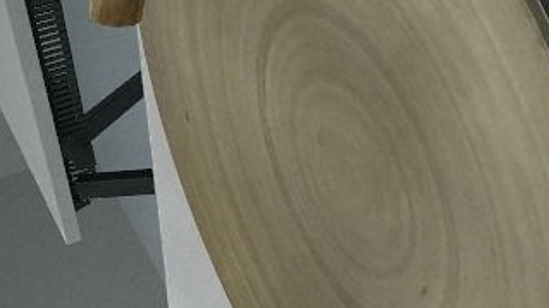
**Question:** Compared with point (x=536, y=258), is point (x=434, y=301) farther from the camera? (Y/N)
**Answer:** Y

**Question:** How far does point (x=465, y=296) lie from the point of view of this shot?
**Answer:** 0.24 m

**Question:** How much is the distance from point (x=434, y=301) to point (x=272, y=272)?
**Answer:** 0.13 m

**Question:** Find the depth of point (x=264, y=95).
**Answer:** 0.33 m

